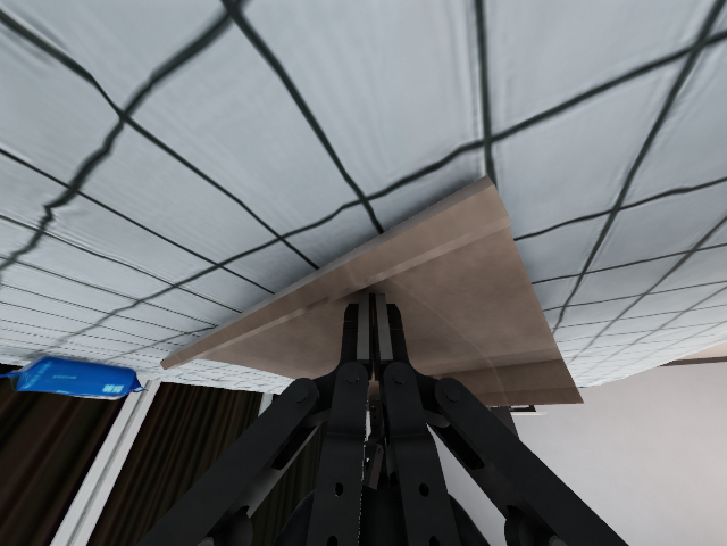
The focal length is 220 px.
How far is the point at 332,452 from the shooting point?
0.206ft

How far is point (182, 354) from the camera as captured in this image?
18.1cm

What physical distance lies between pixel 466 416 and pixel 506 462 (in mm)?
14

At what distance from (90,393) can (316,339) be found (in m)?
0.288

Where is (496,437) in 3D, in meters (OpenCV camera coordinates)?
(0.042, 0.051, 0.069)

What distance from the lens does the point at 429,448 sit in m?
0.063

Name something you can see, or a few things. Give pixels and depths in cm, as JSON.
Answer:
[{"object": "blue snack package", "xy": [114, 386], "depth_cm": 26.2}]

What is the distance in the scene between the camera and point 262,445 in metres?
0.068

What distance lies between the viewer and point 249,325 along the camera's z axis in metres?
0.123

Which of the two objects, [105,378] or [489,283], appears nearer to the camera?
[489,283]

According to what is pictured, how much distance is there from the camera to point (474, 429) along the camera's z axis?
0.071 meters

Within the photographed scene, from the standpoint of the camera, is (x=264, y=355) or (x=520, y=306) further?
(x=264, y=355)

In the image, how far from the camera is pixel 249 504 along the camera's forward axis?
68 mm

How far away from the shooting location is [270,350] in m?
0.213

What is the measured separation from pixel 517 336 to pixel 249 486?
17.5 centimetres

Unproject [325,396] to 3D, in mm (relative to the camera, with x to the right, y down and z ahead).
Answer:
(-14, 46, 82)

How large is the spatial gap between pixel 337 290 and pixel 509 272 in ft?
0.261

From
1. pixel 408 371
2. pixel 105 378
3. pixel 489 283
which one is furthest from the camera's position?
pixel 105 378
